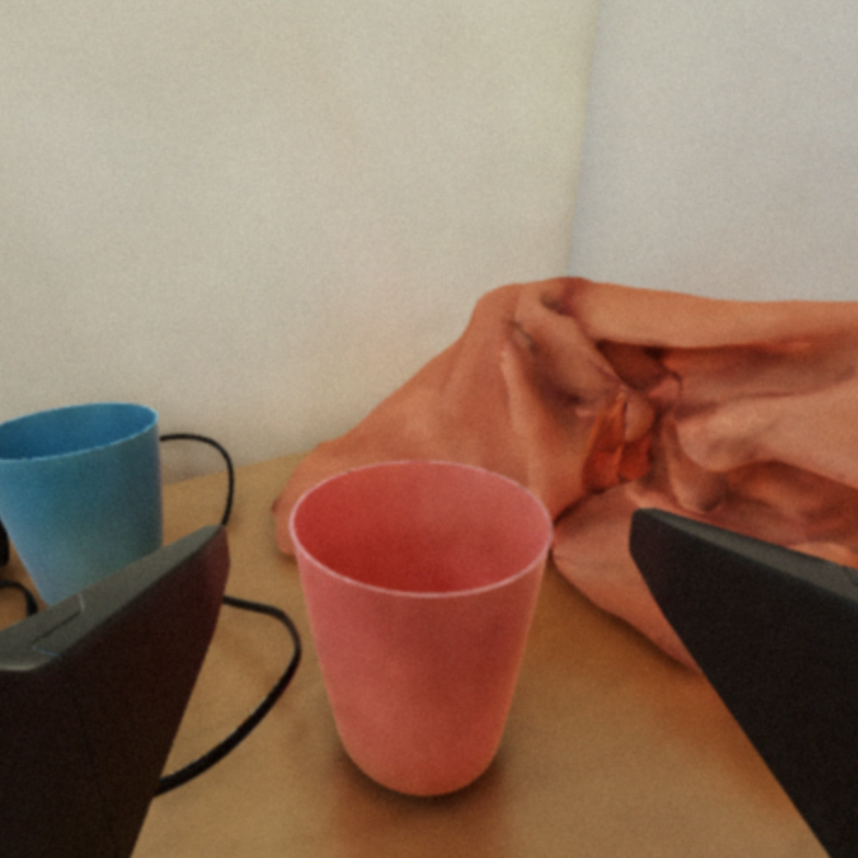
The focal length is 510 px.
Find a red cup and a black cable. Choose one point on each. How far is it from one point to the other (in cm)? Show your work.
Red cup: at (408, 656), depth ~ 12.6 cm
Black cable: at (187, 773), depth ~ 12.8 cm
Gap in the image plane ~ 6.3 cm
Depth gap = 12.8 - 12.6 = 0.2 cm
Distance = sqrt(gap in the image plane**2 + depth gap**2) = sqrt(6.3**2 + 0.2**2) = 6.3 cm
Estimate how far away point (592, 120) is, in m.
0.506
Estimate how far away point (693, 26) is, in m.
0.418
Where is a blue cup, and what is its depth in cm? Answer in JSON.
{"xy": [77, 456], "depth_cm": 20.5}
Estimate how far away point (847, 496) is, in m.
0.209
